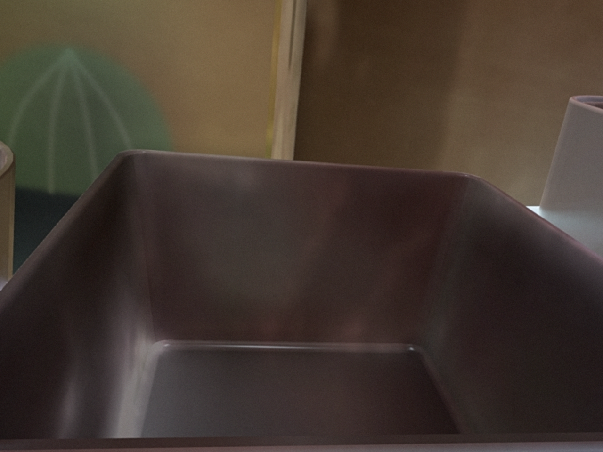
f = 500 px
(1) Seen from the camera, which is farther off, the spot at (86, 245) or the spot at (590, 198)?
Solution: the spot at (590, 198)
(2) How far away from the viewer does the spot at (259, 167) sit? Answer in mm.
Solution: 135 mm
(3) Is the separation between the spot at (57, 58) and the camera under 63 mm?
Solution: no
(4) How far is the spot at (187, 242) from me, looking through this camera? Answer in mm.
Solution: 138 mm
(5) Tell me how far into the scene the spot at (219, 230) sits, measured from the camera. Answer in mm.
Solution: 138 mm
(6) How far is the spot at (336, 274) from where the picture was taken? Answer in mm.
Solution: 147 mm
